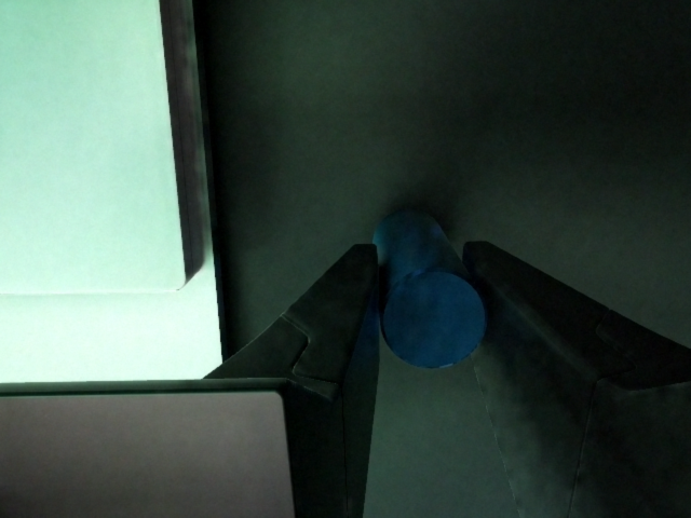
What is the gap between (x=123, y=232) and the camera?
0.390 ft

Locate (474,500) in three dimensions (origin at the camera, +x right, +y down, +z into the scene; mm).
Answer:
(32, 60, 155)

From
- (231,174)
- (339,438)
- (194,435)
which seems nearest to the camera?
(194,435)

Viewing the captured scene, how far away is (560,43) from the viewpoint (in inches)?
5.03

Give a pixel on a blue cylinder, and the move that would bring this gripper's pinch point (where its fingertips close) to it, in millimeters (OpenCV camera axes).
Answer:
(422,303), offset (-1, 4, -23)

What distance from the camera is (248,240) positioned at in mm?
140

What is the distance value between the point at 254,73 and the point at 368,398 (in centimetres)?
7.6

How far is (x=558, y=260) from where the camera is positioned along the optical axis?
5.48 inches

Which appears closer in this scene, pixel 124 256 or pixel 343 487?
pixel 343 487

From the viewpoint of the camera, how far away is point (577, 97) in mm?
130

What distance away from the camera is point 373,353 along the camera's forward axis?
0.301 ft

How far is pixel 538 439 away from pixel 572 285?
0.07m

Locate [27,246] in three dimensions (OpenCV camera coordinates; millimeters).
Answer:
(-61, -2, 120)

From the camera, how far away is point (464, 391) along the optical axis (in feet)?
0.48

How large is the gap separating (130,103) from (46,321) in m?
0.06

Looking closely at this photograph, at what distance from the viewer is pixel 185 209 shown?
12.1cm
